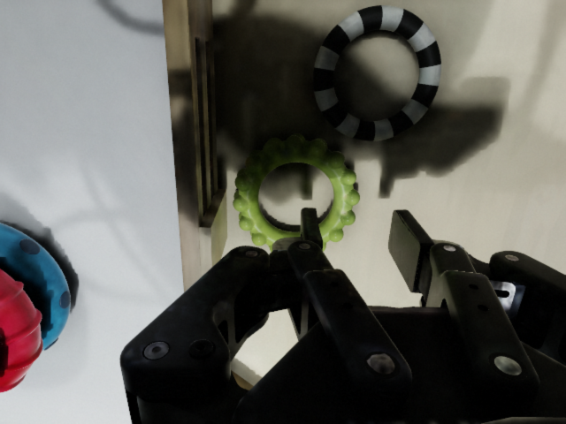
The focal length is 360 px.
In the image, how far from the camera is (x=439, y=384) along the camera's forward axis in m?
0.08

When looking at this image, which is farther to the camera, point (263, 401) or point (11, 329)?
point (11, 329)

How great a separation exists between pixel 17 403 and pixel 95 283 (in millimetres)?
130

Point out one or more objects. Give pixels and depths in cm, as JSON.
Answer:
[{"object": "lime green ring", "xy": [256, 219], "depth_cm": 19.7}]

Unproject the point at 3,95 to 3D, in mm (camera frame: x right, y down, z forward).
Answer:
(-142, -59, 184)

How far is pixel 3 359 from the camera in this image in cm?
18.2

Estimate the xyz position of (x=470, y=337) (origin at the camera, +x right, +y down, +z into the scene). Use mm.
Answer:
(42, 28, 81)

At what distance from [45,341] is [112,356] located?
48 millimetres

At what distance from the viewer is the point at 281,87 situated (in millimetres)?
181

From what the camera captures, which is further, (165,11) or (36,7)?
(36,7)

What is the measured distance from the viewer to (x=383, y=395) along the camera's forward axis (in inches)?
2.69

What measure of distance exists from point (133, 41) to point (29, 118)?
0.07 m

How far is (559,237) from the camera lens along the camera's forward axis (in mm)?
214

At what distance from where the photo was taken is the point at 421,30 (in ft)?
0.53

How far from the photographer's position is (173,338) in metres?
0.08

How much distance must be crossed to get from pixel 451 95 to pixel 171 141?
0.15 metres

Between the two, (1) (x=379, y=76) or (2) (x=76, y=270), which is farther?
(2) (x=76, y=270)

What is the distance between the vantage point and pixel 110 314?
0.24m
